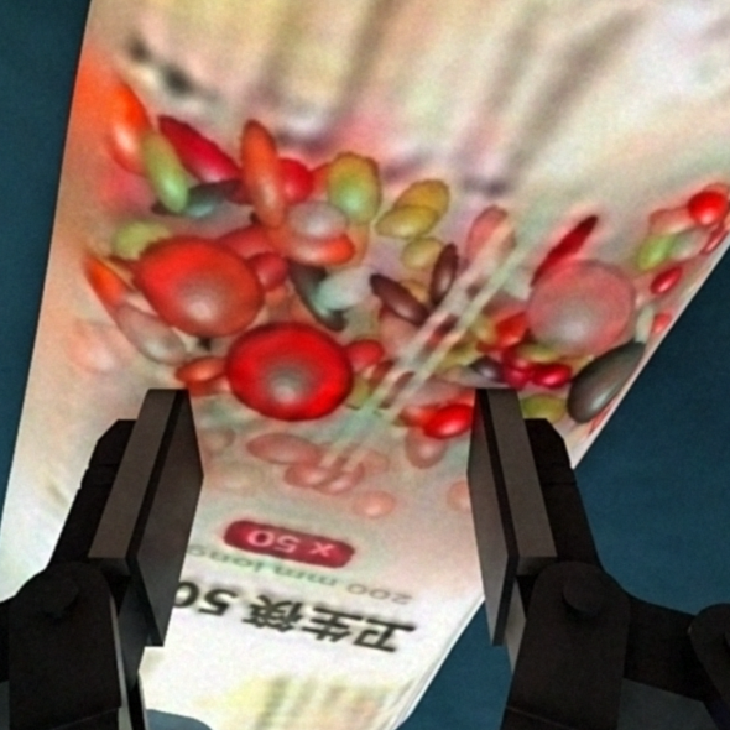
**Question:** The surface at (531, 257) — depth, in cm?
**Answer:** Approx. 11.7 cm

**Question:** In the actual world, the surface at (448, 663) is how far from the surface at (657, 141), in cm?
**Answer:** Approx. 16.7 cm

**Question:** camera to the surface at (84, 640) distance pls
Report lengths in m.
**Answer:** Approx. 0.094 m

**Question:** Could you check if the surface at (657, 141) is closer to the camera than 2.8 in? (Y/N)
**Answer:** N

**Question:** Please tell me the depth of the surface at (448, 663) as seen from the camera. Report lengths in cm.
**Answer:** Approx. 22.5 cm

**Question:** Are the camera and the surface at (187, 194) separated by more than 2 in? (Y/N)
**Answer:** Y

